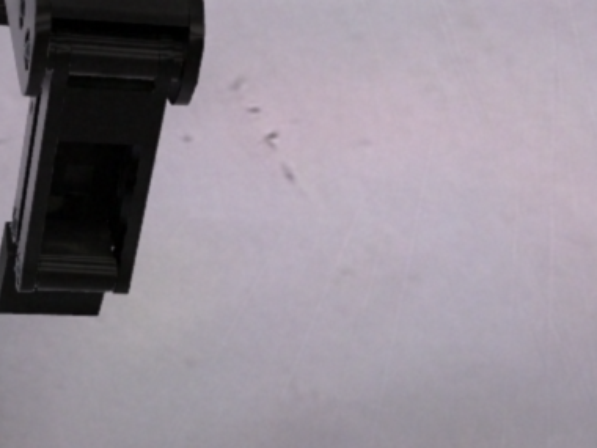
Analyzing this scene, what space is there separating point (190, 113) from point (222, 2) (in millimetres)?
37

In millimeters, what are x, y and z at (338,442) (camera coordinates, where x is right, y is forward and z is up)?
(8, 418, -46)

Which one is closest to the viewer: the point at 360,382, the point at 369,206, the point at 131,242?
the point at 131,242

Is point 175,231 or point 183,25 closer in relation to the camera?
point 183,25

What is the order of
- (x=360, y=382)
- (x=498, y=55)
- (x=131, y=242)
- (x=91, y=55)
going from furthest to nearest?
(x=498, y=55) > (x=360, y=382) > (x=131, y=242) > (x=91, y=55)

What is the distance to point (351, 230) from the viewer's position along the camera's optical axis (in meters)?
0.453

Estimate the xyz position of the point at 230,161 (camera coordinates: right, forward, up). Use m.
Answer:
(-0.016, 0.462, 0.015)

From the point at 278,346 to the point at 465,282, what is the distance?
46 millimetres

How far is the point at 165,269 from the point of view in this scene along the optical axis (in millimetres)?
441

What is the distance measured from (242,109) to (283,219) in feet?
0.110

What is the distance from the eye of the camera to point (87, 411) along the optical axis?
16.41 inches

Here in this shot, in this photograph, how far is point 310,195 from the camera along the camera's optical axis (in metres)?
0.458

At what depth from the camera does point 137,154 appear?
307 mm

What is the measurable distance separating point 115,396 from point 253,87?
0.306 ft

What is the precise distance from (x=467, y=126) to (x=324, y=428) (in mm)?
93

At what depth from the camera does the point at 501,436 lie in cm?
42.3

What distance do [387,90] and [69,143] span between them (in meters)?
0.175

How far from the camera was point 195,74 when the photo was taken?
0.294 m

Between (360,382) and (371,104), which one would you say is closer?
(360,382)

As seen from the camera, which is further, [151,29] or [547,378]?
[547,378]

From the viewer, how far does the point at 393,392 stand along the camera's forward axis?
42.7 centimetres

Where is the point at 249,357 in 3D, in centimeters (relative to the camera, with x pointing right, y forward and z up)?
(-1.1, 42.9, -2.9)

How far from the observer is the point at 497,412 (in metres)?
0.426
